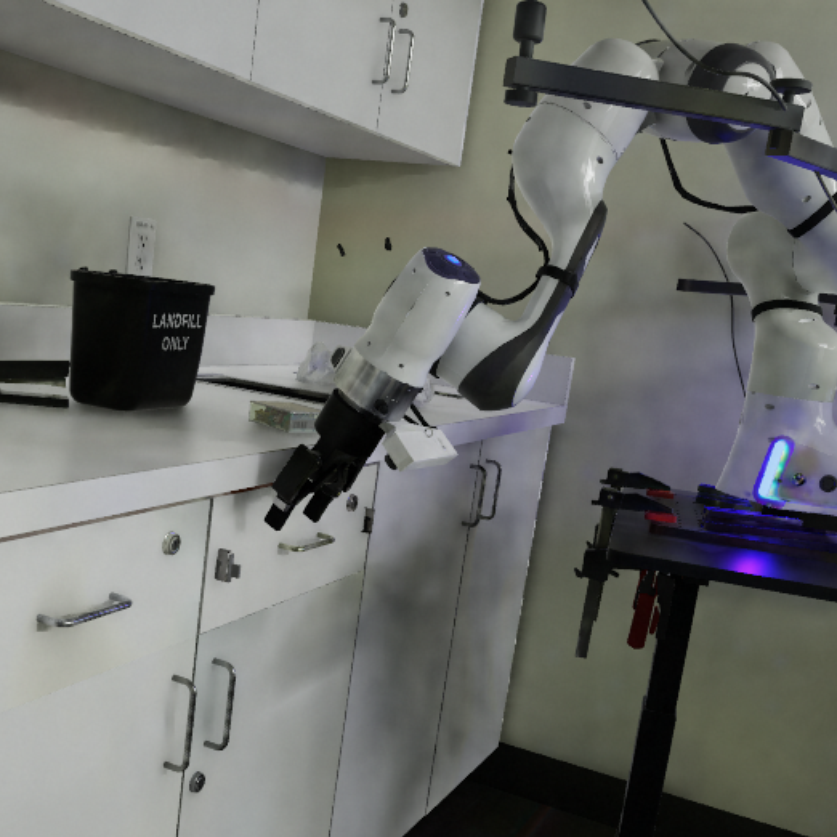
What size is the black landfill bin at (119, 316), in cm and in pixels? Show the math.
Actual size ≈ 16.8 cm
Opposite edges: (122, 410), (142, 275)
Size in the image = √((142 - 122)² + (410 - 275)²) = 136 px
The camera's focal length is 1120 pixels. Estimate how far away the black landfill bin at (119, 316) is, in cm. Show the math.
Distance = focal length · actual size / size in the image = 1120 · 16.8 / 136 = 138.4 cm
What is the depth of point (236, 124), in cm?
211.9
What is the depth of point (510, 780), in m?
2.473
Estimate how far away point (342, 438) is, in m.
1.215
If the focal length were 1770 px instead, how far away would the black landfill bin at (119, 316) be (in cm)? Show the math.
Distance = focal length · actual size / size in the image = 1770 · 16.8 / 136 = 218.6 cm
